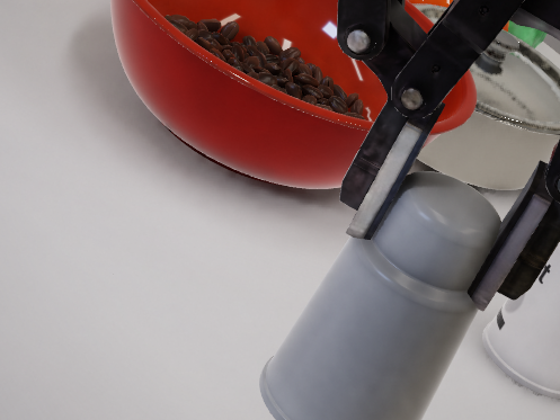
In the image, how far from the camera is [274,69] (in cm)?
81.7

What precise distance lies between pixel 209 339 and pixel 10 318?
2.92 inches

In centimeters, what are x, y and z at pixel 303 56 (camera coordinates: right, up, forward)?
(1.0, 6.7, 85.1)

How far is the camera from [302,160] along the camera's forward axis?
742 mm

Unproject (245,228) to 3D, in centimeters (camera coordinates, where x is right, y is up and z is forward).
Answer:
(-1.3, -0.7, 74.2)

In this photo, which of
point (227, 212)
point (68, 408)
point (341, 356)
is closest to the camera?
point (341, 356)

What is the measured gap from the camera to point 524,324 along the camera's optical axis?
728mm

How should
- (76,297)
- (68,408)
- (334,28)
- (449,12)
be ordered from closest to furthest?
1. (449,12)
2. (68,408)
3. (76,297)
4. (334,28)

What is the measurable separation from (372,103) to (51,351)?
0.26 metres

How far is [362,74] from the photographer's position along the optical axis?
0.84 meters

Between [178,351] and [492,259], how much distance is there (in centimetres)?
19.1

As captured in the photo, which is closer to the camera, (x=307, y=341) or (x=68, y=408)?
(x=307, y=341)

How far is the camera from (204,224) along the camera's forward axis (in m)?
0.73

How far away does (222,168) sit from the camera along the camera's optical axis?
77.3cm

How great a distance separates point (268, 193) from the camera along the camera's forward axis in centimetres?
77.3

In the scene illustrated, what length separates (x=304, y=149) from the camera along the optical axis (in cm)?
73.6

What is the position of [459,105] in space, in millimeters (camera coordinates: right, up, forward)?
(72, 42, 785)

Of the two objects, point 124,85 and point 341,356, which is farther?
point 124,85

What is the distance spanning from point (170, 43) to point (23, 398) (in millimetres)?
178

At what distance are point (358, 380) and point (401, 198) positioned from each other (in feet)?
0.16

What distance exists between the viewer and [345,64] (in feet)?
2.78

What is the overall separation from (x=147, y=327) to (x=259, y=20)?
23.0 cm

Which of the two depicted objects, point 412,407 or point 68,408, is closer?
point 412,407
